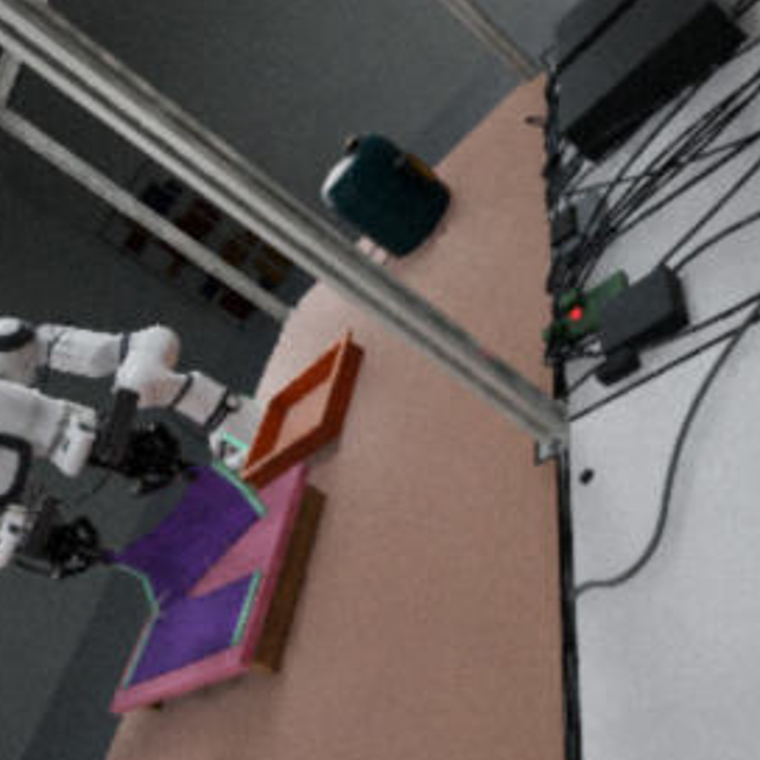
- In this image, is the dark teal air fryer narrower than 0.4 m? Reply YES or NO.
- YES.
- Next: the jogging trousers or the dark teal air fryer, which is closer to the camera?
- The jogging trousers.
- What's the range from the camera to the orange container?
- Approximately 1.64 m.
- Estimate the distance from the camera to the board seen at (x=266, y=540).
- Approximately 1.13 m.
